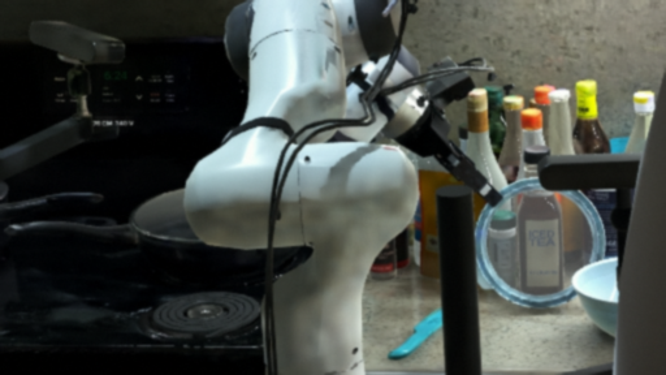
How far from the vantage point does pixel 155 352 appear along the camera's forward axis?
125.87 inches

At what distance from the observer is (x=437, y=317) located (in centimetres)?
339.2

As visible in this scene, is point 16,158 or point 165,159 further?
point 165,159

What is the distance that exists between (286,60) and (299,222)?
0.20 metres

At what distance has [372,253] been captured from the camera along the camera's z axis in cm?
259.0

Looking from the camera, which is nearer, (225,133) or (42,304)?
(42,304)

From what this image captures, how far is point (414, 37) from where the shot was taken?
370.1 cm

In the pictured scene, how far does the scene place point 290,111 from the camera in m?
2.62

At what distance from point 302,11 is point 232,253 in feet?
2.54

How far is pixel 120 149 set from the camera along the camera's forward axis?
3735mm

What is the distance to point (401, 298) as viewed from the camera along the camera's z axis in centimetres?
349.1

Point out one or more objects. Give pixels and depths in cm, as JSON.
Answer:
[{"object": "black pan", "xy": [225, 259], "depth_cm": 341.6}, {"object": "tall bottle", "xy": [561, 145], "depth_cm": 353.6}]

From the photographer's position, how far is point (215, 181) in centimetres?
256.4

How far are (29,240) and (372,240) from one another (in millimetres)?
1249

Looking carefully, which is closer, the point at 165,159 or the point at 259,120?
the point at 259,120

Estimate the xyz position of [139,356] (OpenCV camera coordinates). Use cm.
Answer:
(-26.0, 22.7, 320.0)

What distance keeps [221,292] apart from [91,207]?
17.55 inches

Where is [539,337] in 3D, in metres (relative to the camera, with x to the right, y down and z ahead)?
(0.287, 0.209, 3.312)
